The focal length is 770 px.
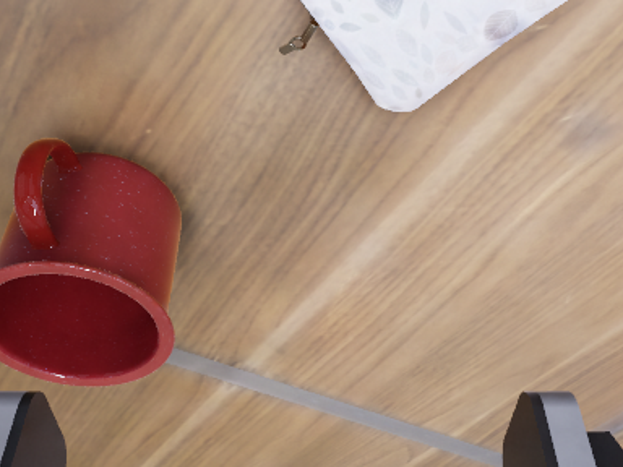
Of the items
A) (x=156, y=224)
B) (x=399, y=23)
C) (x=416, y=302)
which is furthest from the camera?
(x=416, y=302)

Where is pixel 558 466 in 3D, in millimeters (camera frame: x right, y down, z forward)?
(33, 31, 103)

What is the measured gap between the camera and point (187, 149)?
36.8 centimetres

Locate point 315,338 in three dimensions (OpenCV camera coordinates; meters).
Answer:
(0.003, 0.065, 0.479)

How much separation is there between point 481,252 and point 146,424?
28.4 centimetres

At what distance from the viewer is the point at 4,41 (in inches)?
12.76

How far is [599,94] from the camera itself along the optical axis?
343 millimetres

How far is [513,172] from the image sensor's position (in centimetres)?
37.8

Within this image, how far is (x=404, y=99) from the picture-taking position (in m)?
0.334

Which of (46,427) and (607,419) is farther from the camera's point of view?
(607,419)

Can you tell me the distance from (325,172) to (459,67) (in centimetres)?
8.8

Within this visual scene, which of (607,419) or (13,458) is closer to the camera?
(13,458)

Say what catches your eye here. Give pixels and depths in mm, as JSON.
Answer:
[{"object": "red cup", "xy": [109, 326], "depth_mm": 388}]

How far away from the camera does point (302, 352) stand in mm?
491

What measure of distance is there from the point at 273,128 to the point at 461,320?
183 mm

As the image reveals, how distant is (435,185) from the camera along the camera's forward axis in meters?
0.384

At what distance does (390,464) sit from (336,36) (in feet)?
1.297

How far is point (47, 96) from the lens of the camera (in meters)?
0.345
